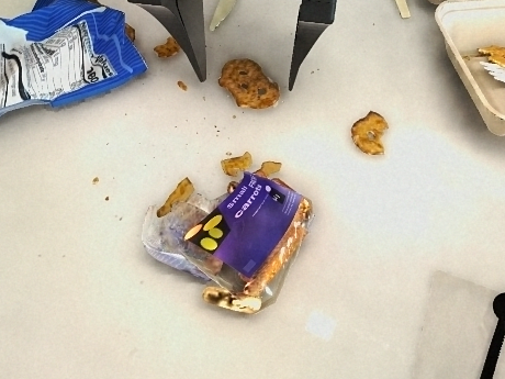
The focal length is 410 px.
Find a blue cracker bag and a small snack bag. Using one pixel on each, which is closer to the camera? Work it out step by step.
Blue cracker bag: at (81, 32), depth ≈ 33.7 cm
Small snack bag: at (240, 249), depth ≈ 26.6 cm
Depths: 26.6 < 33.7
Closer: small snack bag
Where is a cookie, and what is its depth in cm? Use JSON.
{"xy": [233, 78], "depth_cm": 36.9}
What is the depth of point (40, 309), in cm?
27.8
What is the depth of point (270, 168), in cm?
33.6
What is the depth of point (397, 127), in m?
0.368
